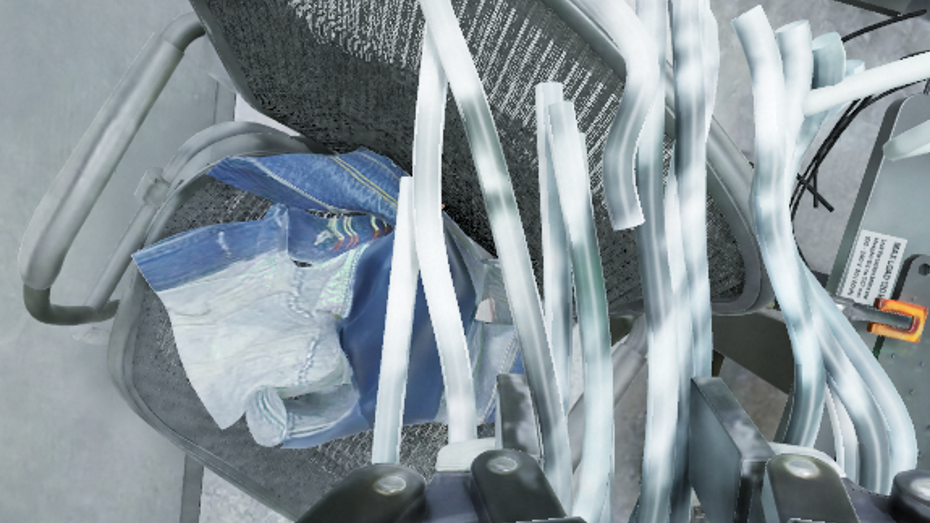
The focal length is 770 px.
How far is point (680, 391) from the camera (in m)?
0.17
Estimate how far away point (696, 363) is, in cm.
17.0
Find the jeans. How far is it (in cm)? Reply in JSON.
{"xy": [222, 276], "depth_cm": 87.1}
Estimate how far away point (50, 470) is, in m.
1.48
